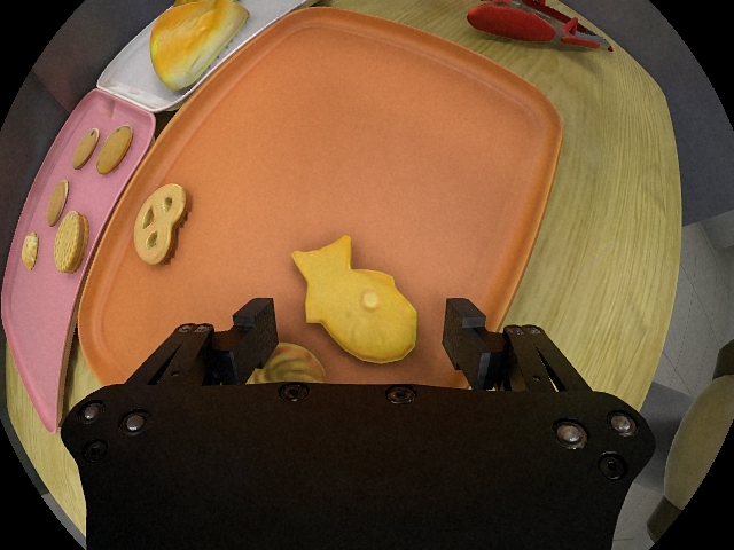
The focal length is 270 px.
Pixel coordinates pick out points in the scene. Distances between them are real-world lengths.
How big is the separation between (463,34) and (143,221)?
264mm

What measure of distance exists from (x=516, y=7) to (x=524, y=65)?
136 millimetres

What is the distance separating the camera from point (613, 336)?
12.0 centimetres

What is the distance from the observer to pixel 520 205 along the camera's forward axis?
12.2cm

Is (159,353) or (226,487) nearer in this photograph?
(226,487)

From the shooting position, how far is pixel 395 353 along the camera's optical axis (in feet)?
0.347

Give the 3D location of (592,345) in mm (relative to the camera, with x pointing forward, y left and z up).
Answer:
(120, -135, -42)

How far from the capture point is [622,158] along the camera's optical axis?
0.136 m

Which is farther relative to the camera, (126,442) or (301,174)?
(301,174)

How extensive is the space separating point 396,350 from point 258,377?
59 mm

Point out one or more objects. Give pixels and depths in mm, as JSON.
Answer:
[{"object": "yellow textured round cookie", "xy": [67, 242], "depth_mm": 110}, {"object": "pretzel-shaped cookie", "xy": [168, 212], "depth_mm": 117}, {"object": "golden triangular pastry", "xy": [192, 46], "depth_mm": 117}, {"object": "yellow fish-shaped cookie", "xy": [387, 314], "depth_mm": 106}]

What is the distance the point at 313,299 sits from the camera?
11.0 cm

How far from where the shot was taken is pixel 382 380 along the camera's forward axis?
116 millimetres

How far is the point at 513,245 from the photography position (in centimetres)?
11.6

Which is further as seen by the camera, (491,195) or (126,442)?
(491,195)

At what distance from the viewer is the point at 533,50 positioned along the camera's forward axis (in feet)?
0.487

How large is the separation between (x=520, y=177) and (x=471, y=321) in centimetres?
10.3

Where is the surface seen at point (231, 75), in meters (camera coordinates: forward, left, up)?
(0.131, 0.091, 0.134)
